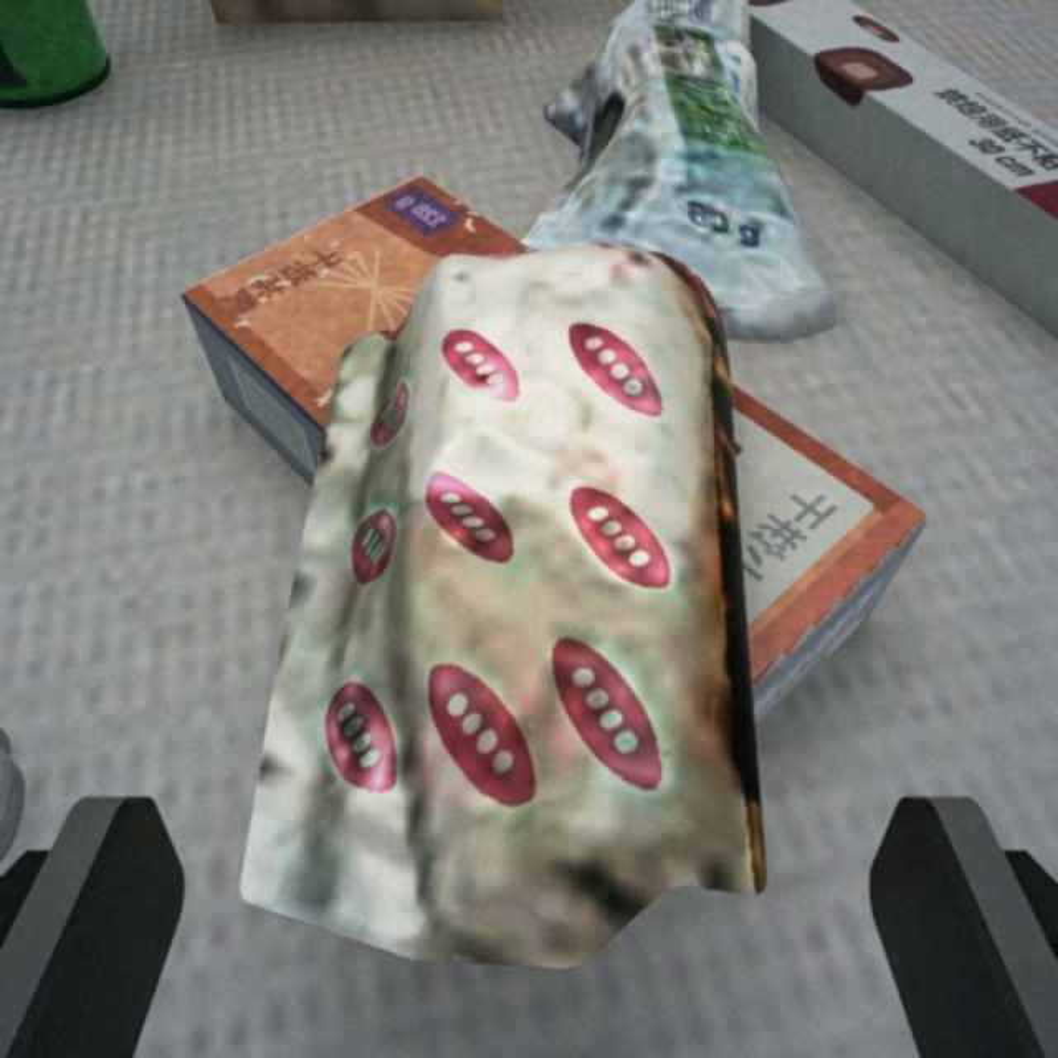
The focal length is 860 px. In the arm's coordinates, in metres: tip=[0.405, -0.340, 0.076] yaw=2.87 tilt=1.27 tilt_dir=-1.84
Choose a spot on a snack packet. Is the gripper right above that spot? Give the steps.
Snack packet: pixel (495, 807)
Spot straight below the gripper: (528, 885)
Offset right in the image ≈ -0.006 m
Offset up in the image ≈ 0.013 m
Image right, in the arm's axes = (cos(yaw), sin(yaw)) = (cos(2.87), sin(2.87)) = (-0.963, 0.268)
Image up, in the arm's axes = (-sin(yaw), cos(yaw)) = (-0.268, -0.963)
Move = offset right * image right + offset up * image up = -0.006 * (-0.963, 0.268) + 0.013 * (-0.268, -0.963) = (0.002, -0.014) m
Goal = tip + move = (0.405, -0.340) + (0.002, -0.014) = (0.407, -0.354) m
Length of the move = sqrt(0.002^2 + (-0.014)^2) = 0.014 m
Lined up (within 0.02 m)? 0.014 < 0.02, so yes
